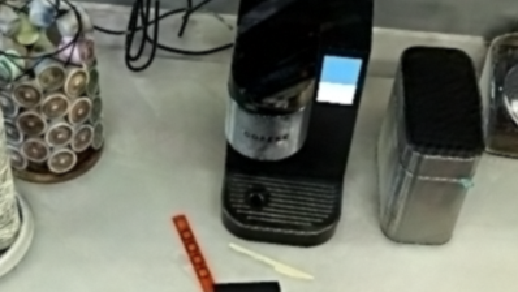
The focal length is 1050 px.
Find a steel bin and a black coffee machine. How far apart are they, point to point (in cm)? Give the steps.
Steel bin: pixel (426, 187), depth ~ 162.7 cm
Black coffee machine: pixel (290, 24), depth ~ 156.6 cm
Offset in the image plane ~ 32.0 cm
Depth offset = 162.7 - 156.6 = 6.1 cm
Distance = sqrt(offset in the image plane**2 + depth offset**2) = sqrt(32.0**2 + 6.1**2) = 32.6 cm
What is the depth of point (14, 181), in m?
1.806
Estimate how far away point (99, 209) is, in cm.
177.6
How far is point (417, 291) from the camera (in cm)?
169.4
